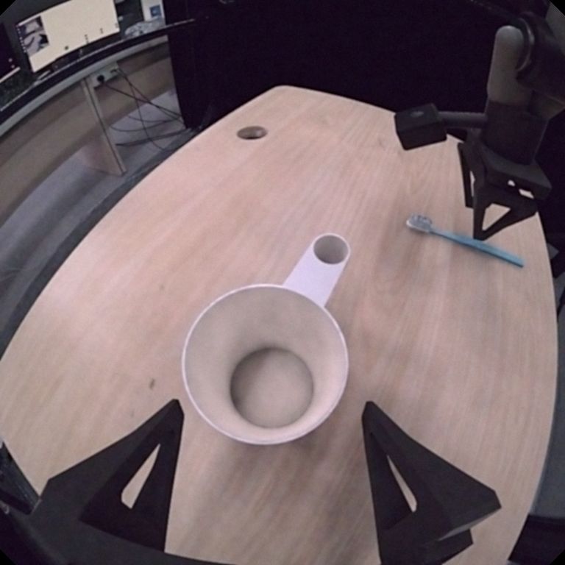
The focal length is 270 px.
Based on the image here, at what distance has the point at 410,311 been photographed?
0.228m

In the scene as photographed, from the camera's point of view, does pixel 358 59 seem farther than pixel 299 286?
Yes

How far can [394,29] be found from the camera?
0.680 metres

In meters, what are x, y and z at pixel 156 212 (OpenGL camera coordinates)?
(-0.152, 0.085, -0.292)

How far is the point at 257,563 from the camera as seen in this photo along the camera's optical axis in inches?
4.76

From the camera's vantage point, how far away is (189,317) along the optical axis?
22.5 centimetres

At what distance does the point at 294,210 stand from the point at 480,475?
0.331 m

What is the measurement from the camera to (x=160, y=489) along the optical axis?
0.274ft

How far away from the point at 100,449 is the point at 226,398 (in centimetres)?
13.3

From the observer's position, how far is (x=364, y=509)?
14.5 centimetres

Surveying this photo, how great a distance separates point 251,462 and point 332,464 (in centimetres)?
6.0

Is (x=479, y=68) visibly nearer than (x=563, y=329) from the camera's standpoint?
Yes

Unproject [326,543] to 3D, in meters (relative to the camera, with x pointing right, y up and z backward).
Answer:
(0.033, -0.195, -0.131)

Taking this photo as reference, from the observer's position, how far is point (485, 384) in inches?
7.44

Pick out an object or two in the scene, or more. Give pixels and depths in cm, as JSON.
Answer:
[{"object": "white cup", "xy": [257, 377], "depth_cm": 19.8}, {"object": "blue toothbrush", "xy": [417, 225], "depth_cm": 27.1}]

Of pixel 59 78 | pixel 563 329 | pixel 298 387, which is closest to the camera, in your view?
pixel 298 387

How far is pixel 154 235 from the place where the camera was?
27.3 cm

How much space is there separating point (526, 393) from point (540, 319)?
0.337 ft
